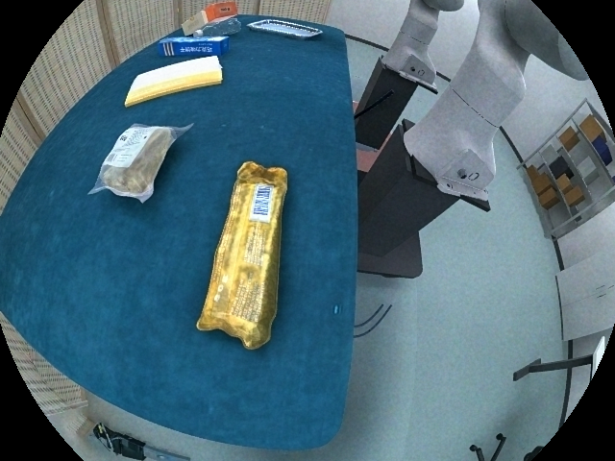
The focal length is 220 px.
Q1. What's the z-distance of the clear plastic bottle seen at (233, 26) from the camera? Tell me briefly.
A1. Depth: 47.6 cm.

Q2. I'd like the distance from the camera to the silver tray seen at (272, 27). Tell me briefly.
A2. Roughly 59.8 cm from the viewpoint.

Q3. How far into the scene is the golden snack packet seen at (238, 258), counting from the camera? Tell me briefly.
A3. About 19.1 cm.

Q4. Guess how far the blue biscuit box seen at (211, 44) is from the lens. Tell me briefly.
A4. About 38.2 cm.

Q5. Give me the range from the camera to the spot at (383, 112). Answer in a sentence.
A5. I'd say 72.3 cm.

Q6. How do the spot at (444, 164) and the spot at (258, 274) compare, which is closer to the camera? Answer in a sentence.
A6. The spot at (258, 274) is closer.

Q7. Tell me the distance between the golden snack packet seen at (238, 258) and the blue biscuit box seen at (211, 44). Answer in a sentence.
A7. They're about 56.1 cm apart.

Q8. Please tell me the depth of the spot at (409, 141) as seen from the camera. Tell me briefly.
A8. 34.6 cm, roughly.

